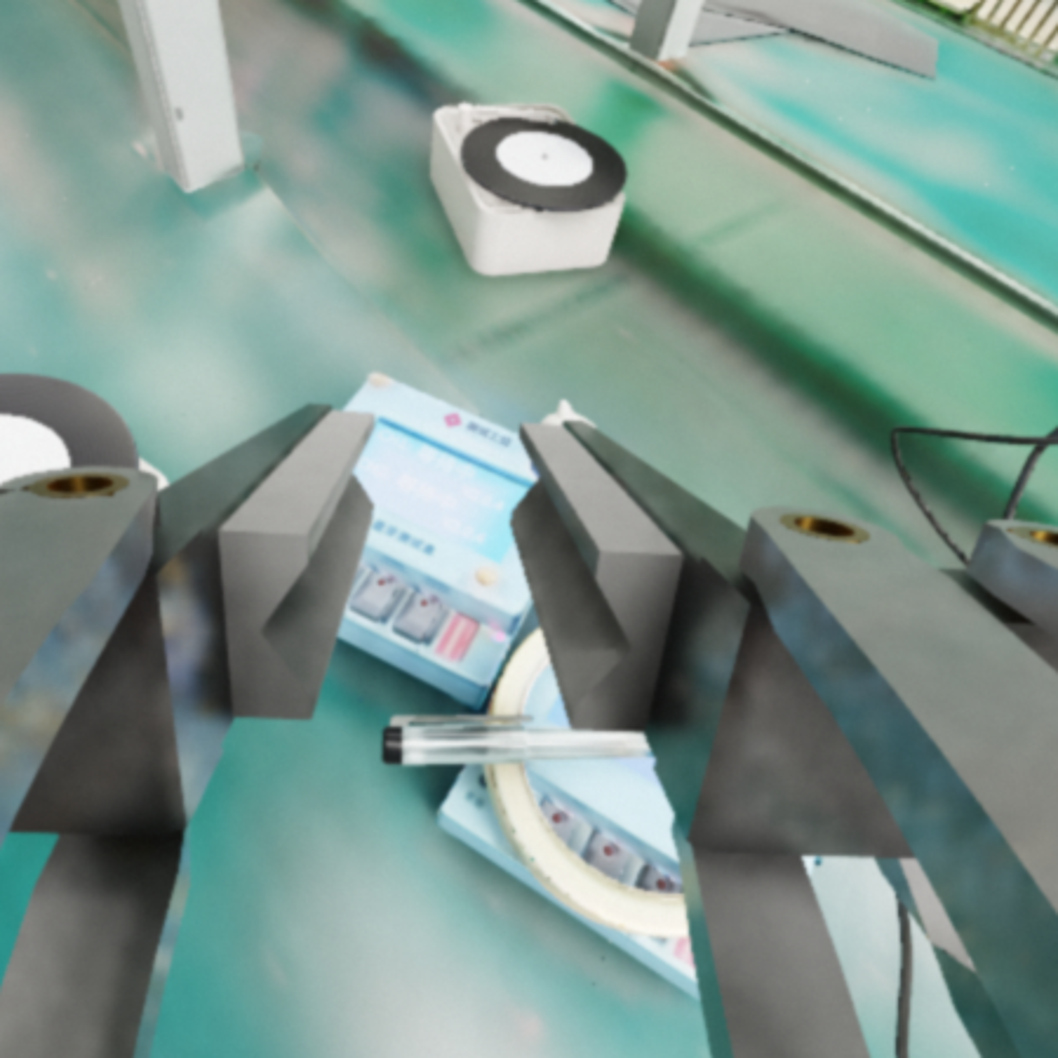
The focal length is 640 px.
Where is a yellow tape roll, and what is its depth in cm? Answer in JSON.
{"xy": [558, 856], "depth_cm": 16.7}
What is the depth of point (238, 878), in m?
0.21
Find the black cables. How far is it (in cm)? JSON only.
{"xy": [1012, 506], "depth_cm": 22.3}
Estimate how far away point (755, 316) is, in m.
0.42
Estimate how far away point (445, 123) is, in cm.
41.9
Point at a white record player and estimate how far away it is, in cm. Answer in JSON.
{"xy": [523, 161], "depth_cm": 39.2}
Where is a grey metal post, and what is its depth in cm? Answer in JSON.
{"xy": [182, 95], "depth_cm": 35.7}
